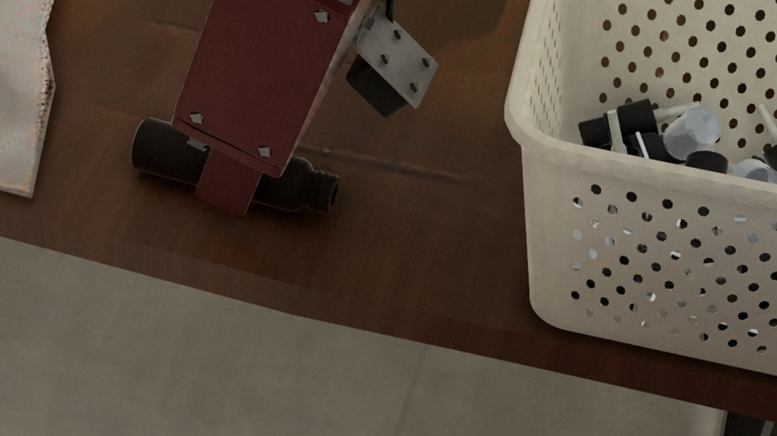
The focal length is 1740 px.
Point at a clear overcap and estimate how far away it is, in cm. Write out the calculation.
Pixel: (697, 136)
Edges: (667, 151), (716, 115)
Apparent size = √((716 - 667)² + (151 - 115)²) = 61 px
Physical size ≈ 2.6 cm
Depth = focal length · physical size / apparent size = 1740 · 2.6 / 61 = 74.2 cm
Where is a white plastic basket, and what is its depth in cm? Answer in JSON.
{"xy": [665, 328], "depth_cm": 67.7}
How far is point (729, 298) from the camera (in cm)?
68.3
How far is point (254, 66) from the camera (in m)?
0.585
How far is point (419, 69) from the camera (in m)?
0.672
